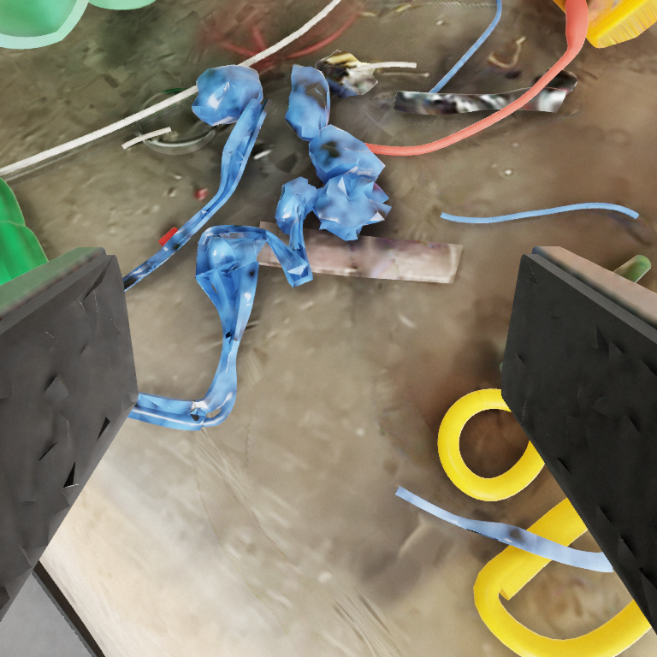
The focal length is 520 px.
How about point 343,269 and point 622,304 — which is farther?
point 343,269

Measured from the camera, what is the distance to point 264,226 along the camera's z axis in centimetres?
21.0

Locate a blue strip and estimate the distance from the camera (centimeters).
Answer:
(516, 534), 16.0 centimeters

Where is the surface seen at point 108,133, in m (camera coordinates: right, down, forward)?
(-0.096, -0.085, 0.224)

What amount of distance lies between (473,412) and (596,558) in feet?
0.182

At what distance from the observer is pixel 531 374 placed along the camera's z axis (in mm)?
71

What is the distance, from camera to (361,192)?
20.1 centimetres

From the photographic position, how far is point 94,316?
0.066 m

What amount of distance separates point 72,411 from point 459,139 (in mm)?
205

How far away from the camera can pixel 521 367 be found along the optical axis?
0.075m

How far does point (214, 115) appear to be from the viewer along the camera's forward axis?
0.221m

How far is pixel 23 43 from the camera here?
0.130m

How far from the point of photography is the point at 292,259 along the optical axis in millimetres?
198

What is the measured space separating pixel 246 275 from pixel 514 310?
0.129 meters

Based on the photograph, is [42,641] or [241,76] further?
[42,641]

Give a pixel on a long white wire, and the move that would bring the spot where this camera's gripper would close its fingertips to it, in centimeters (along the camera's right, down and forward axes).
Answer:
(21,163), offset (-12.6, -6.8, 13.4)

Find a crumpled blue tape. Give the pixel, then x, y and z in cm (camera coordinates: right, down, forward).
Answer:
(347, 200), at (0.7, -5.0, 20.1)

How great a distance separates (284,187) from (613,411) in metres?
0.172

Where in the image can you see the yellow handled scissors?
[516,636]

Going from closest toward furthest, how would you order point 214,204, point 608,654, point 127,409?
point 127,409 → point 608,654 → point 214,204

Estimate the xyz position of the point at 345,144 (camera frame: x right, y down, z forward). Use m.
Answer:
(0.007, -0.075, 0.210)
